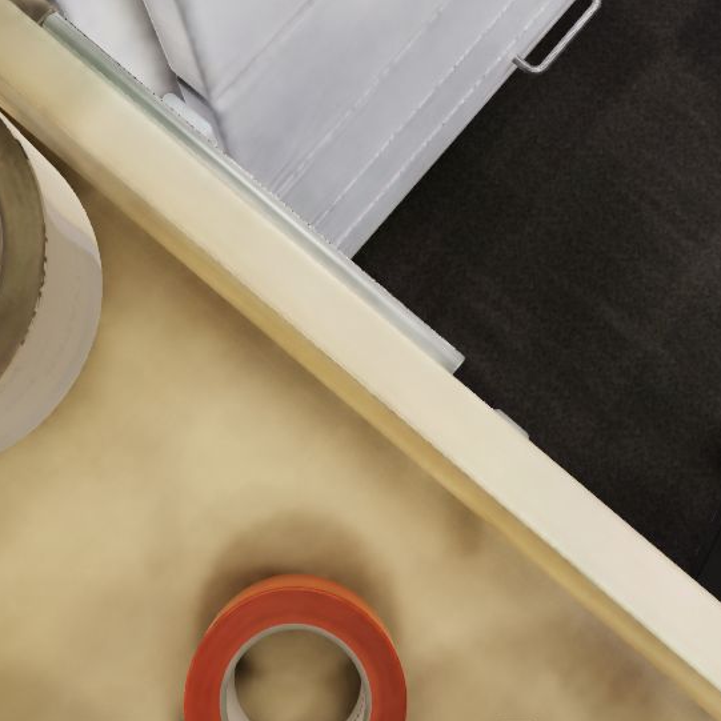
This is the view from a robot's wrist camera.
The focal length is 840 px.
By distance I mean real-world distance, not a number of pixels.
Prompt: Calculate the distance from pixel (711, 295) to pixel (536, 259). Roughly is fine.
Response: 8 inches

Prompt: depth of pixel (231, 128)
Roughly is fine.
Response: 11 inches

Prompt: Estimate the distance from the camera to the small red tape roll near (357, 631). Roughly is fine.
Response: 8 inches

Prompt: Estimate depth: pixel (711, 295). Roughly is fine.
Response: 39 inches

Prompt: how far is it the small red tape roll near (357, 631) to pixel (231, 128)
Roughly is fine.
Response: 7 inches

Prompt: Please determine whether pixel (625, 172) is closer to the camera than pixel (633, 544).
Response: nope

